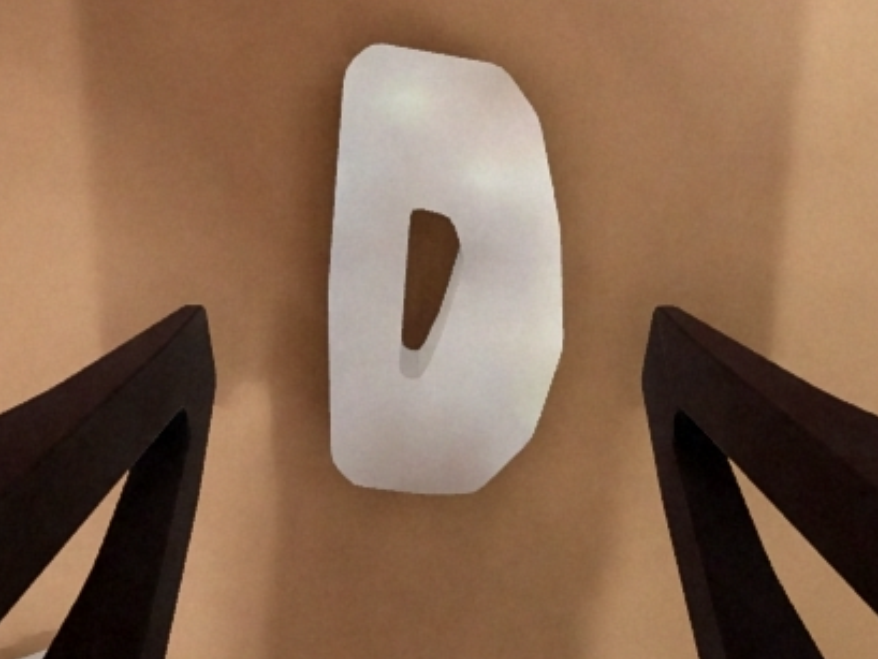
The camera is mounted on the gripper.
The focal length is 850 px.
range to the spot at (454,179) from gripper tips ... 2.4 cm
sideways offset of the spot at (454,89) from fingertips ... right by 0.4 cm
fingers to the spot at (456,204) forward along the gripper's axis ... 1.5 cm
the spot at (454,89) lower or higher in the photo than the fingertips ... higher
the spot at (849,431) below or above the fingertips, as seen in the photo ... below
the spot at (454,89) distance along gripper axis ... 2.1 cm
